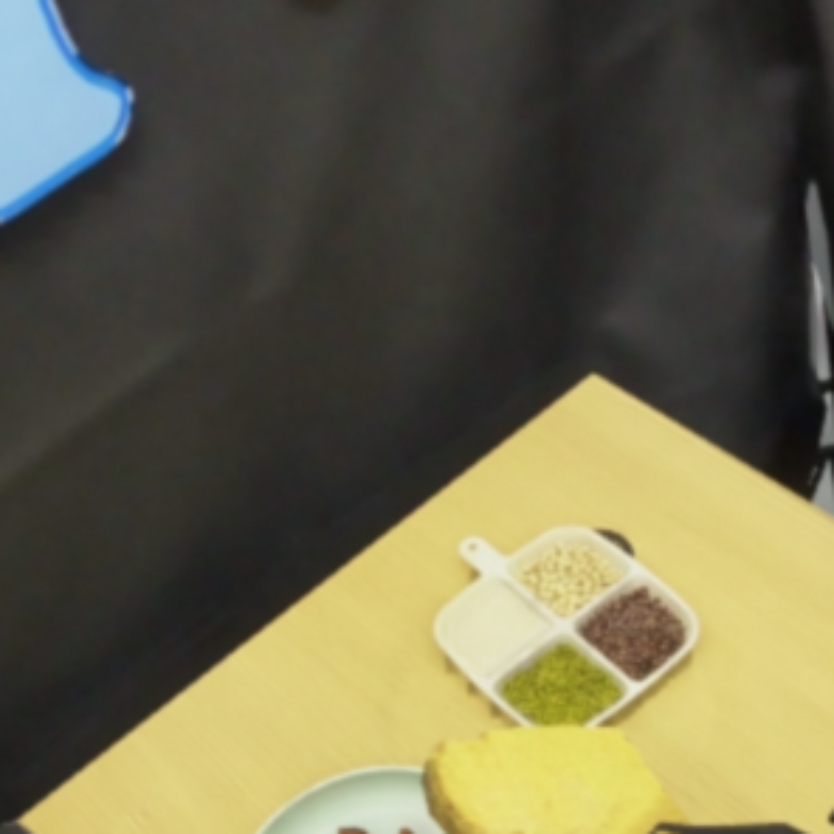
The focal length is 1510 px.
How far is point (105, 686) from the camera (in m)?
1.238
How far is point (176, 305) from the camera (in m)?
1.138
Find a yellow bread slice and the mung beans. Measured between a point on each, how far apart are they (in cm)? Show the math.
Yellow bread slice: pixel (587, 790), depth ≈ 76.4 cm
Mung beans: pixel (562, 674), depth ≈ 110.8 cm
Offset across the image ≈ 3.1 cm
Depth offset = 110.8 - 76.4 = 34.4 cm
Total distance = √(offset across the image² + depth offset²) = √(3.1² + 34.4²) = 34.5 cm
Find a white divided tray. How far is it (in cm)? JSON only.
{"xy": [505, 567], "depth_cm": 117.8}
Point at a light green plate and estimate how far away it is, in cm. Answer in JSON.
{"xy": [395, 807], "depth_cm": 106.5}
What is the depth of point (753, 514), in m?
1.203
